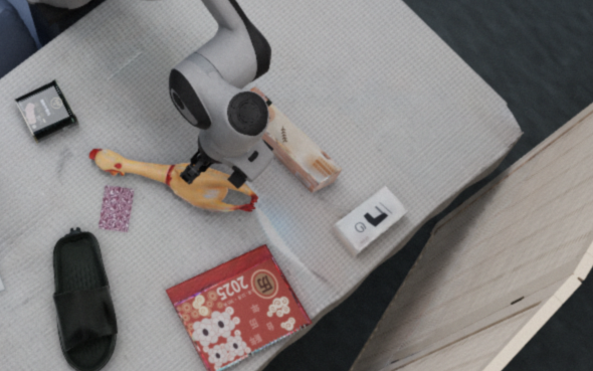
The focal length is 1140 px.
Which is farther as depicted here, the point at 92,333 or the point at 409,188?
the point at 409,188

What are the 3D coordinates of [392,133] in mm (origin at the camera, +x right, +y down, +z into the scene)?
(197, -107, 2335)

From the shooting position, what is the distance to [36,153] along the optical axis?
2.241m

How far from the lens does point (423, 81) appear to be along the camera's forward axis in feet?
7.772

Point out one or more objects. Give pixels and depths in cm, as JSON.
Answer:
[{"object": "black slipper", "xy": [84, 279], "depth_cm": 217.6}, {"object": "dark rectangular tin", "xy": [41, 110], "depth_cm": 221.3}, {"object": "white box", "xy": [366, 222], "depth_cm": 222.6}, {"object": "rubber chicken", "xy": [213, 181], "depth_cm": 219.6}, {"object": "red calendar", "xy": [213, 301], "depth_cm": 219.5}]

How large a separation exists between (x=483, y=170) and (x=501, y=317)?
0.886 metres

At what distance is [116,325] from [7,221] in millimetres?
296

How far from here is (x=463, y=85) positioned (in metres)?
2.377

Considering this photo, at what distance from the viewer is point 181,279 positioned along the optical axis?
2216 millimetres

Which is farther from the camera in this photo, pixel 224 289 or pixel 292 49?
pixel 292 49

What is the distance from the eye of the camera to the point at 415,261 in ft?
9.730

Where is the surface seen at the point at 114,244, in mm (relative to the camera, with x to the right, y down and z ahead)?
(-356, 116, 2216)

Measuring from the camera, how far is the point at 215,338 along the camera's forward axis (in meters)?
2.181

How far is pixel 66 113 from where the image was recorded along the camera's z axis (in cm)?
221.6

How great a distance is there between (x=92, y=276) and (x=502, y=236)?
78.2cm

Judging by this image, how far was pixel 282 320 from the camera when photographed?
7.235ft

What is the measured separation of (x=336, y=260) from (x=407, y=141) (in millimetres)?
293
